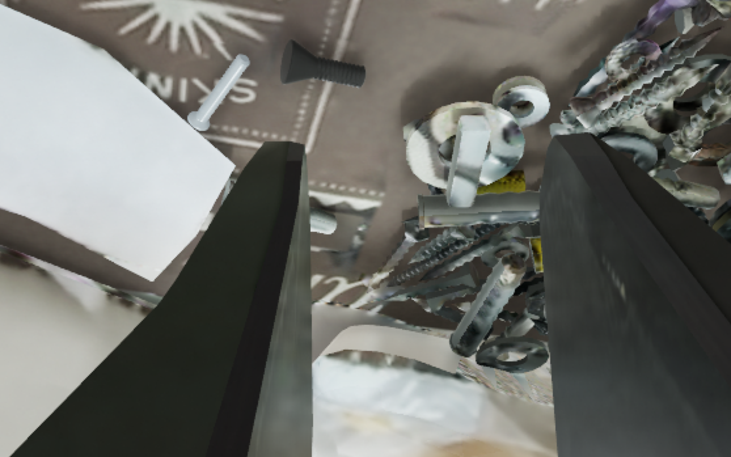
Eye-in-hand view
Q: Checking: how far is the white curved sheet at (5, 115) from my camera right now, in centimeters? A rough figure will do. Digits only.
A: 13
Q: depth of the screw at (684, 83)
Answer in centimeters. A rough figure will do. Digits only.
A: 12
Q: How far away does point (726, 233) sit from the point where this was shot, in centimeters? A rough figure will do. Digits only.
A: 14
